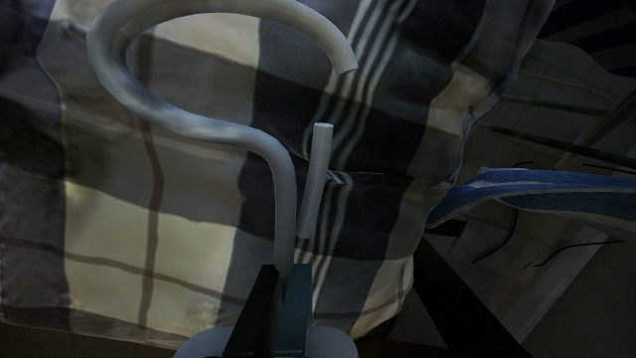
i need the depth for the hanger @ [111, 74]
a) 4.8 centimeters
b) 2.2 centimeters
a)
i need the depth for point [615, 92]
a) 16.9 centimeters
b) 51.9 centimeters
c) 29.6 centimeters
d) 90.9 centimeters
d)
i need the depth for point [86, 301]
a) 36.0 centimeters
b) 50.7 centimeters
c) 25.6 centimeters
c)
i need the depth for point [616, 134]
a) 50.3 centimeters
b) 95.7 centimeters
b)
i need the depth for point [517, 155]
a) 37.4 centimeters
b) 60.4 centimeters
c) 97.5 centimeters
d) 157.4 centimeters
c)
